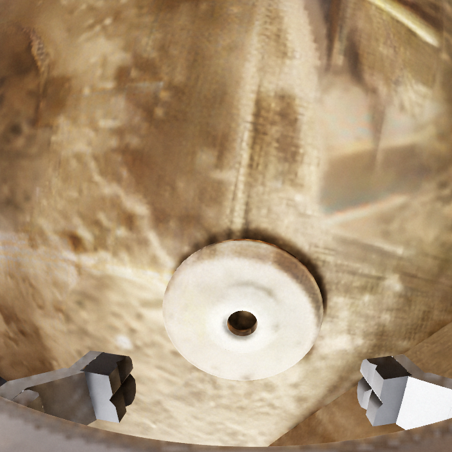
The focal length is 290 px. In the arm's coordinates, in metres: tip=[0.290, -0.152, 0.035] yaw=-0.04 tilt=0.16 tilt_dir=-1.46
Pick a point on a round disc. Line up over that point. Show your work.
Round disc: at (276, 348)
Where the gripper would land: (245, 324)
Error right in the picture ≈ 0.014 m
Error up in the picture ≈ -0.011 m
Picture right, in the arm's axes = (cos(yaw), sin(yaw)) = (cos(-0.04), sin(-0.04)) = (0.999, -0.040)
Picture up, in the arm's axes = (-sin(yaw), cos(yaw)) = (0.040, 0.999)
Move = error right * picture right + error up * picture up = 0.014 * (0.999, -0.040) + (-0.011) * (0.040, 0.999) = (0.014, -0.012) m
Goal = tip + move = (0.290, -0.152) + (0.014, -0.012) = (0.304, -0.164) m
Distance to move = sqrt(0.014^2 + (-0.012)^2) = 0.018 m
Lined up to begin with (within 0.02 m)? 0.018 < 0.02, so yes
